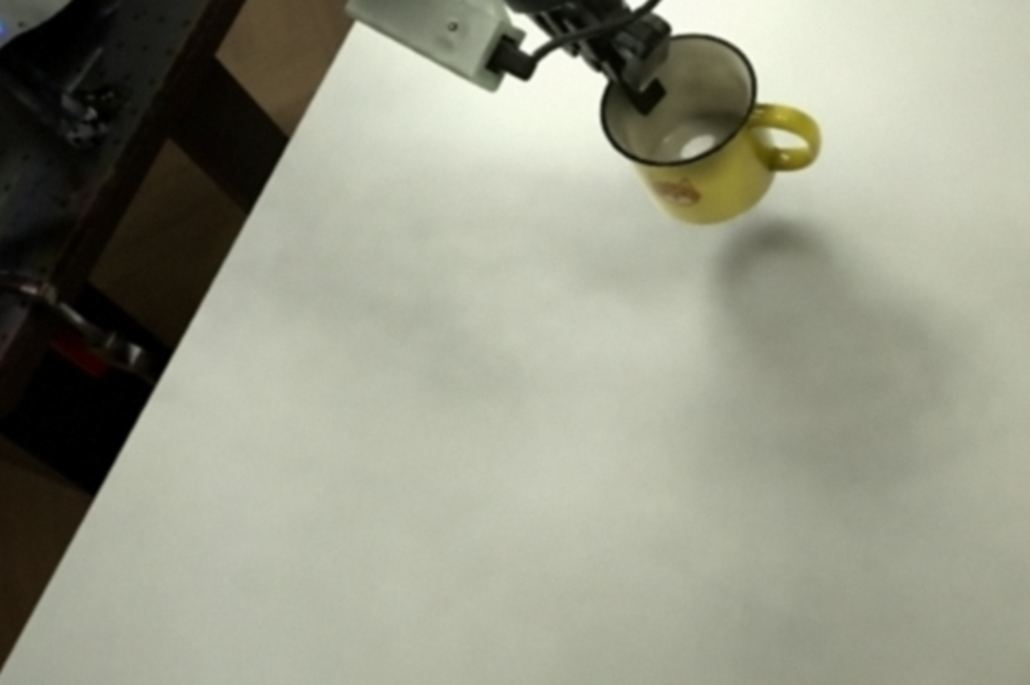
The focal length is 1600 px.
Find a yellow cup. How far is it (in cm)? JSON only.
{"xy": [700, 132], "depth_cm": 103.6}
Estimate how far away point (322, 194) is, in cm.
124.6
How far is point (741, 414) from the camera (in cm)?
98.4
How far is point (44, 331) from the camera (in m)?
1.246
